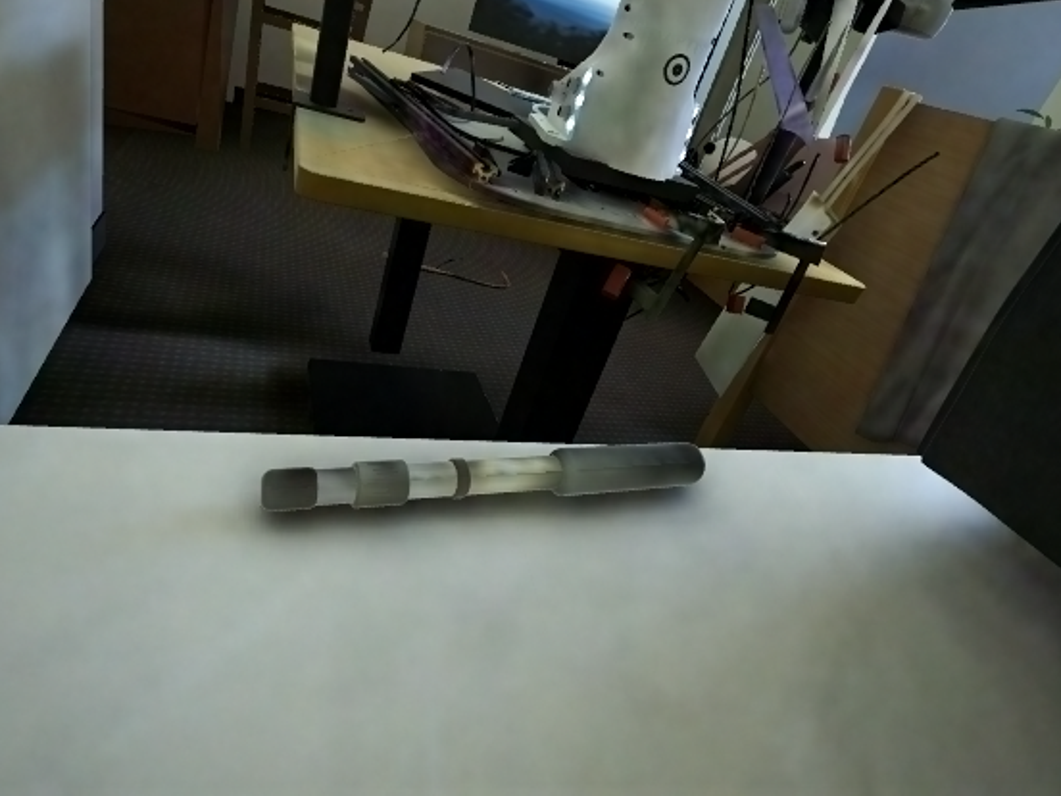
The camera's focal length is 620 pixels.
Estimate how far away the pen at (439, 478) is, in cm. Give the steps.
True size ≈ 8.4 cm
Edges: (259, 491), (561, 470)
Size in pixels = √((561 − 259)² + (491 − 470)²) = 303 px
Depth = focal length × true size / size in pixels = 620 × 8.4 / 303 = 17.2 cm
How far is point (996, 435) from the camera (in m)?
0.185
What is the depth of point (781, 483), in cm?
23.9
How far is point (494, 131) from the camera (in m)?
0.864
